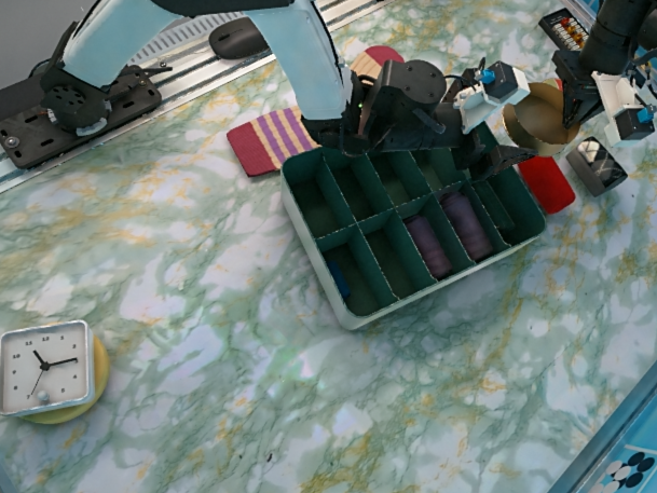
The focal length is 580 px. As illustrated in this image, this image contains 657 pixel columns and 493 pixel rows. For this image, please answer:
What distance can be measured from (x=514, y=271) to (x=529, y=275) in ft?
0.077

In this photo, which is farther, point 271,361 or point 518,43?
point 518,43

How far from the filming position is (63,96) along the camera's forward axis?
0.672 m

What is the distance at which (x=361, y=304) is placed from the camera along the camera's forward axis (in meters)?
0.768

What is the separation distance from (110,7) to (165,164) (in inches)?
10.79

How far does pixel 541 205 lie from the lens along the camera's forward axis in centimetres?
86.7

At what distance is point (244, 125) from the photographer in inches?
32.32

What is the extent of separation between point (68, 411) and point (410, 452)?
0.382 meters

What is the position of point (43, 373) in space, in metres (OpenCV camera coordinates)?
(-0.283, 0.124, 0.625)

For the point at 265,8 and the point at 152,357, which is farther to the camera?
the point at 152,357

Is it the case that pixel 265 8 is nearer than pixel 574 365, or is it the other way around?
pixel 265 8

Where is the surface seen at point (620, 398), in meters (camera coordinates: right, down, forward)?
(0.399, 0.206, 0.784)

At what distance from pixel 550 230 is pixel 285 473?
0.500 metres

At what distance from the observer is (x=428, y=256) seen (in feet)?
2.484

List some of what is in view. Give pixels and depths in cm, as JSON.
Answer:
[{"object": "white square alarm clock", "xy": [46, 369], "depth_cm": 62.4}, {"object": "red rolled sock", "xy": [551, 185], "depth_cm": 82.3}]

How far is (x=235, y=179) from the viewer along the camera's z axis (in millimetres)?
801

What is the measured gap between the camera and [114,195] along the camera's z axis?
76.8 centimetres

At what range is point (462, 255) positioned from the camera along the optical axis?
0.752m
